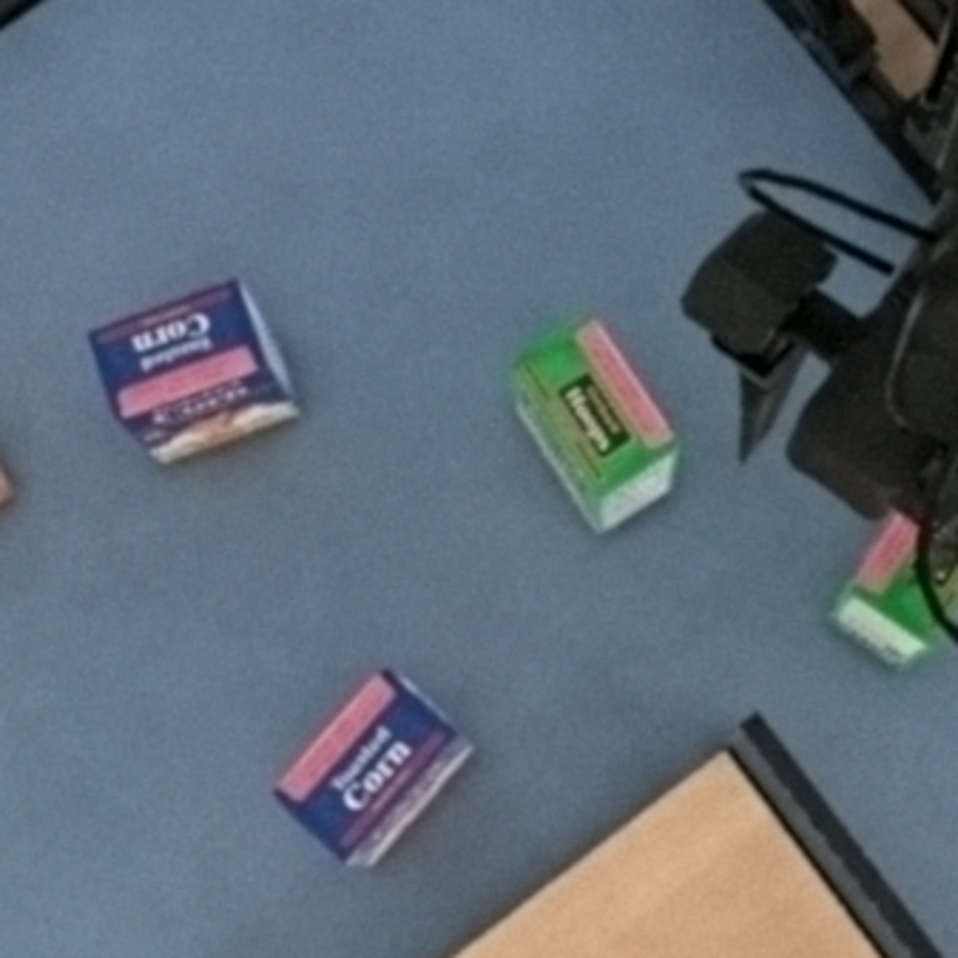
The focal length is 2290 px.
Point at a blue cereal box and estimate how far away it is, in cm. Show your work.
Location: (351, 808)
Edge pixels: (315, 836), (431, 705)
Apparent span = √((431 - 315)² + (836 - 705)²) = 175 px
Actual span ≈ 7.4 cm
Distance from the camera = focal length × actual span / apparent span = 2290 × 7.4 / 175 = 96.8 cm
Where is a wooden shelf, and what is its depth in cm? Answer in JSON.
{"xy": [686, 925], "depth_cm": 103.7}
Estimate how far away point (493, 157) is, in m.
1.19
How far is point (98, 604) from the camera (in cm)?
113.4
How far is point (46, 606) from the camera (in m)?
1.14
